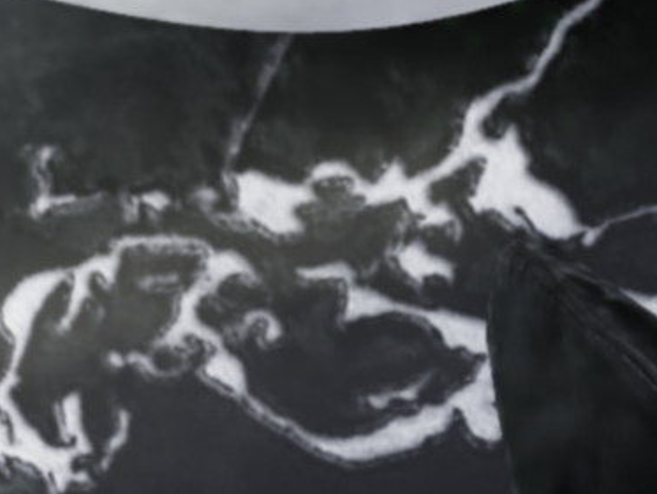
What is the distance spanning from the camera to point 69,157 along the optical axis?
0.22 meters

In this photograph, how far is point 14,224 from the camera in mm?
221

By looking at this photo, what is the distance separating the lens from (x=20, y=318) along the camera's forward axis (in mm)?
226

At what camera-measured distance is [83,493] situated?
0.777 feet

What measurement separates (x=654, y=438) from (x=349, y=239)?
0.12m

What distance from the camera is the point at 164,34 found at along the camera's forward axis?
0.21m

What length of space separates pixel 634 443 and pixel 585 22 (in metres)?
0.11

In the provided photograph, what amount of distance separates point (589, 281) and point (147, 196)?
98 mm

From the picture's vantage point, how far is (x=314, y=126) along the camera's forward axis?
0.717 ft

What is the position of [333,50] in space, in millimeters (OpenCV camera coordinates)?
(1, -27, 215)

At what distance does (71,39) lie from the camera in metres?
0.21

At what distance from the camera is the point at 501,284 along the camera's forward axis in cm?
15.0

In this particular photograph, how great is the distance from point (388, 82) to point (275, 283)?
3.4 centimetres

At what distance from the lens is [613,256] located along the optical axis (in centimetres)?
22.9

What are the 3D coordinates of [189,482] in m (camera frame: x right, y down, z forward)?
(-0.021, 0.036, 0.237)

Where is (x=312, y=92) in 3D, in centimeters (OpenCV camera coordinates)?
(-0.2, -2.2, 21.7)
